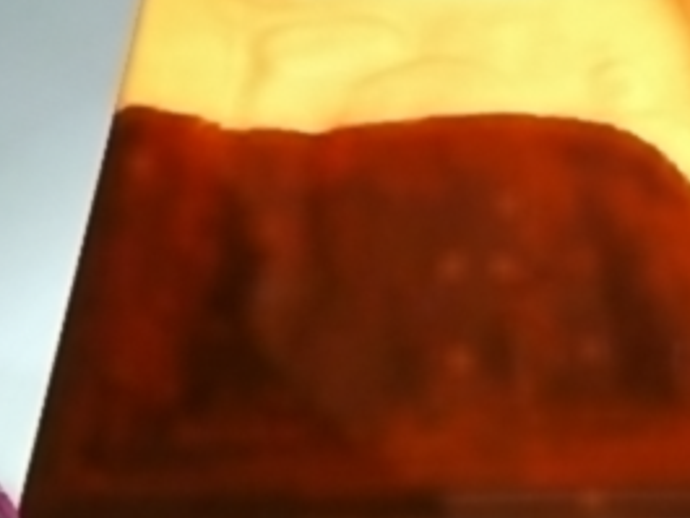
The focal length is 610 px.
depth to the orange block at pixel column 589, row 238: 4 cm
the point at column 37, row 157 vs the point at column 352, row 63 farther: the point at column 37, row 157
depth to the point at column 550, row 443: 3 cm
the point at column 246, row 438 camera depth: 3 cm
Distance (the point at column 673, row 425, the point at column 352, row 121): 3 cm
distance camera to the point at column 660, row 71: 5 cm
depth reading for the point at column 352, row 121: 5 cm
